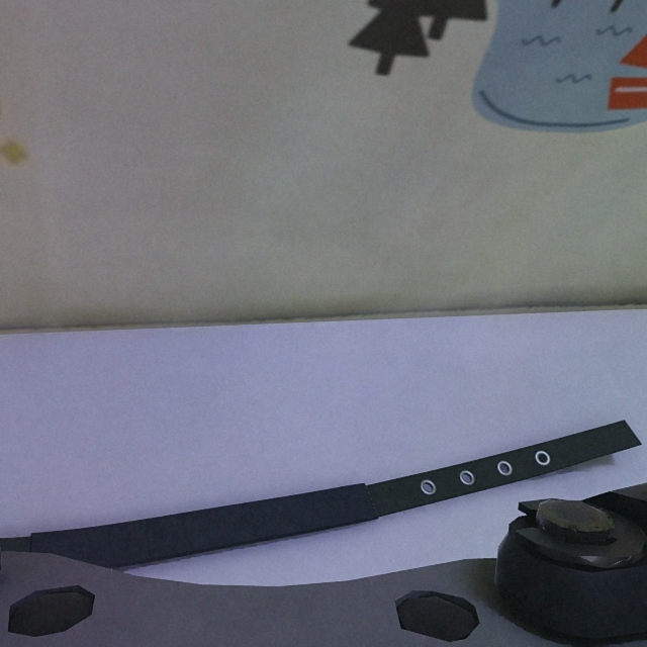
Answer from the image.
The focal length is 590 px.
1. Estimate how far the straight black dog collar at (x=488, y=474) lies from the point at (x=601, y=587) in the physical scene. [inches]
The distance is about 13.6 in.
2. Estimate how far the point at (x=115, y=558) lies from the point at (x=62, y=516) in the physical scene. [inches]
The distance is about 1.5 in.
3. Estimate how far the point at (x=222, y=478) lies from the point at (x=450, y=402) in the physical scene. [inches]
The distance is about 6.3 in.
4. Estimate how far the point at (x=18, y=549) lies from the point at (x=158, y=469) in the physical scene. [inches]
The distance is about 2.9 in.
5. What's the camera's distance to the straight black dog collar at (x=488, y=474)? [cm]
Approximately 36.2 cm.
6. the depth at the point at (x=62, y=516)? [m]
The depth is 0.290 m.
